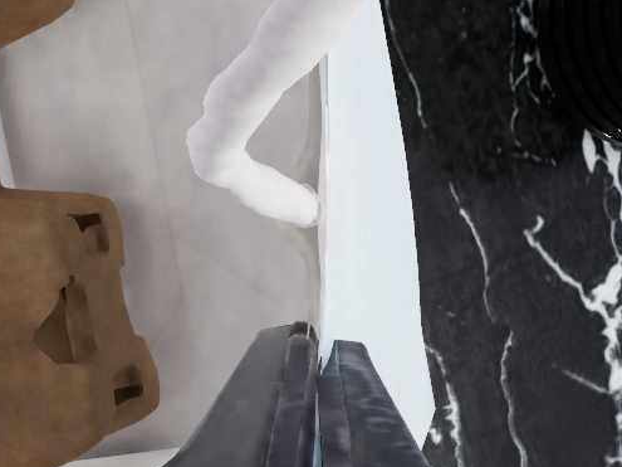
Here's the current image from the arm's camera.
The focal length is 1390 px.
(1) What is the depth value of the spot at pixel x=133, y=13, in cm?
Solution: 40.9 cm from the camera.
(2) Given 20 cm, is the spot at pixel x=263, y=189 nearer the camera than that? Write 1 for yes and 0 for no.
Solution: 1
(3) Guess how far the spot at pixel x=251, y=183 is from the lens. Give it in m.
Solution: Close to 0.121 m.
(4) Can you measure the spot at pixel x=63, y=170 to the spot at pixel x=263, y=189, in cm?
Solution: Roughly 30.0 cm.
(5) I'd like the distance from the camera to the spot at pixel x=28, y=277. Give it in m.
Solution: The spot at pixel x=28, y=277 sits about 0.324 m away.
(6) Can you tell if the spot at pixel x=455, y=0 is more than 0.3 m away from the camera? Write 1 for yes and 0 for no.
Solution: 1
